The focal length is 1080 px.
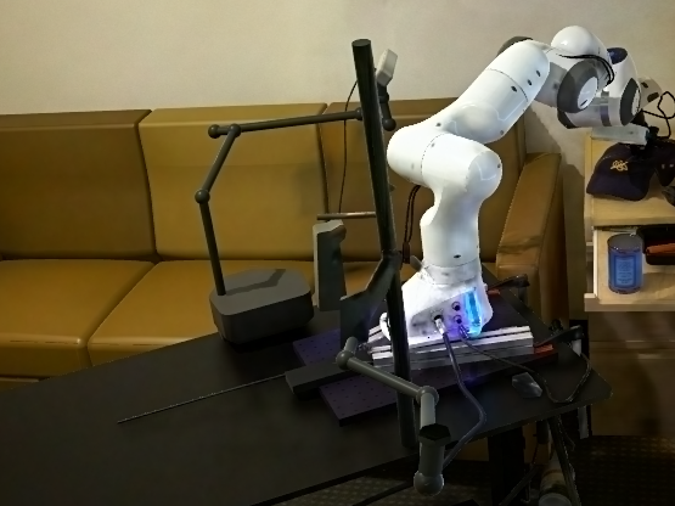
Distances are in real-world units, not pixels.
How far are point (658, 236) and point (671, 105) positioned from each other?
623mm

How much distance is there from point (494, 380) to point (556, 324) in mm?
201

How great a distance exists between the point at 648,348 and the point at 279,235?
3.781ft

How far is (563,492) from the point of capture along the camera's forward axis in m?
2.766

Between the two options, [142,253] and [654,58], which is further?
[142,253]

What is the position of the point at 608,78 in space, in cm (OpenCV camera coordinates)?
(57.4, -37.0, 229.2)

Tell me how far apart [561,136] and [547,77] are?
3.470 ft

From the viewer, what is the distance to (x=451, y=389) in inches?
81.23

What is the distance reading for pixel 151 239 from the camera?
3.454 metres

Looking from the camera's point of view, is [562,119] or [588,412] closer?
[562,119]

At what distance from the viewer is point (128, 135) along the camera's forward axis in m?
3.356

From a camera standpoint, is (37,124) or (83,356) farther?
(37,124)

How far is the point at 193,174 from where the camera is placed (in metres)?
3.332

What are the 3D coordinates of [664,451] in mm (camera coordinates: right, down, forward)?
(901, 547, 2974)

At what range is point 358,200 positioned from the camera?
10.539 ft

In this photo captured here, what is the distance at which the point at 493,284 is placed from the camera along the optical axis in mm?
2420

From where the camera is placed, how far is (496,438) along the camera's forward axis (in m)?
2.326
